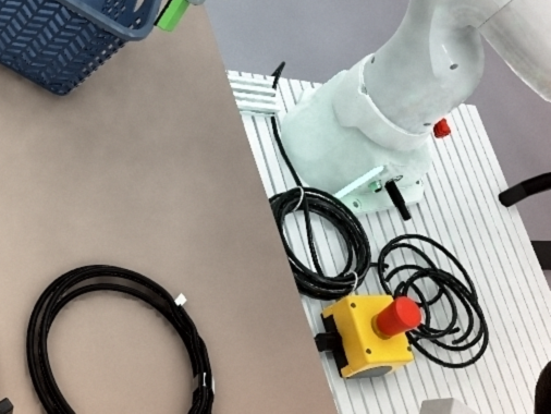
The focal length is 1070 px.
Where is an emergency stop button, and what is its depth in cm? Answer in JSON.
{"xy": [370, 349], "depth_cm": 116.4}
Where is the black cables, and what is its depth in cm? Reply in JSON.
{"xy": [440, 363], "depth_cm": 122.4}
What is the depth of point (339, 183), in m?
1.309
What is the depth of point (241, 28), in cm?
269.5
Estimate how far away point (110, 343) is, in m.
0.902
